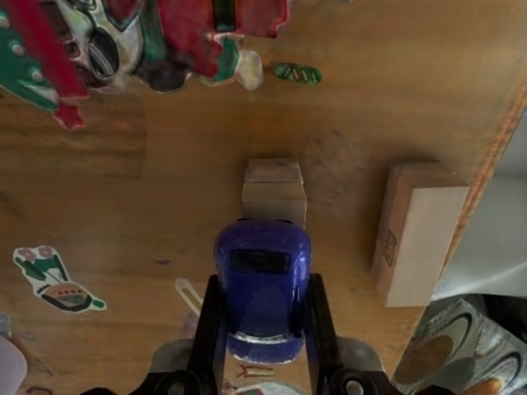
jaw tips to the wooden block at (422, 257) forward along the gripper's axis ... 25 mm
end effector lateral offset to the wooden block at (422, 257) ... right 78 mm
